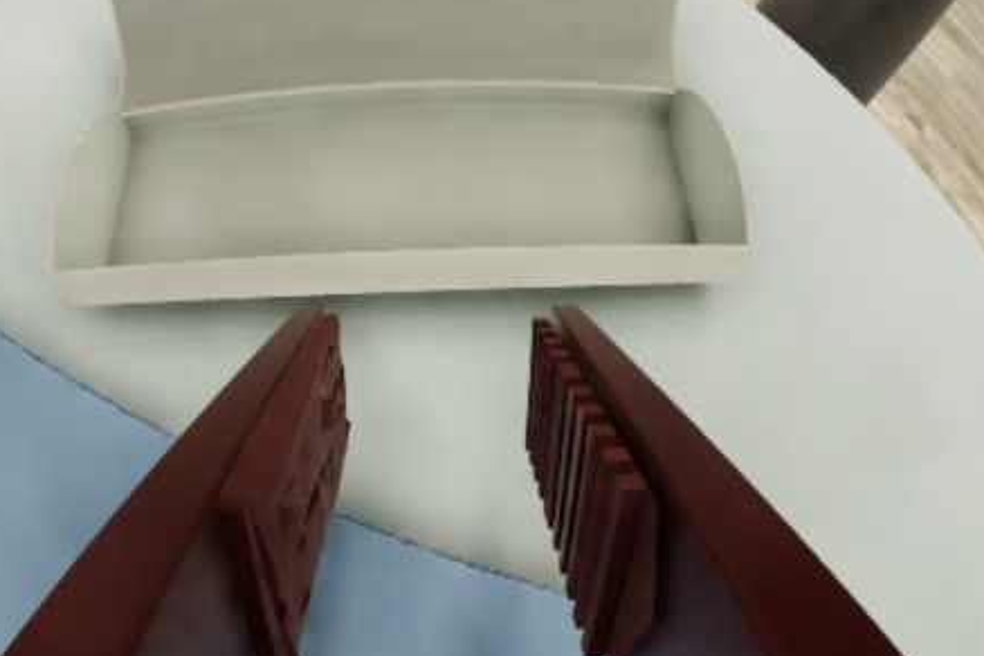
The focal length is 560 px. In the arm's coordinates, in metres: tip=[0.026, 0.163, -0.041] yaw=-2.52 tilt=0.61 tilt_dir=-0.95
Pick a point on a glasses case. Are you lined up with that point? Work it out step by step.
Glasses case: pixel (439, 39)
Going straight down, the gripper lands at: (437, 413)
Error right in the image ≈ 0.001 m
Error up in the image ≈ 0.090 m
Image right, in the arm's axes = (cos(yaw), sin(yaw)) = (cos(-2.52), sin(-2.52)) = (-0.813, -0.582)
Image up, in the arm's axes = (-sin(yaw), cos(yaw)) = (0.582, -0.813)
Move = error right × image right + error up × image up = 0.001 × (-0.813, -0.582) + 0.090 × (0.582, -0.813) = (0.052, -0.074) m
New position = tip + move = (0.026, 0.163) + (0.052, -0.074) = (0.078, 0.089) m
Length of the move = √(0.052² + (-0.074)²) = 0.090 m
Lined up (within 0.02 m)? 0.090 ≥ 0.02, so no
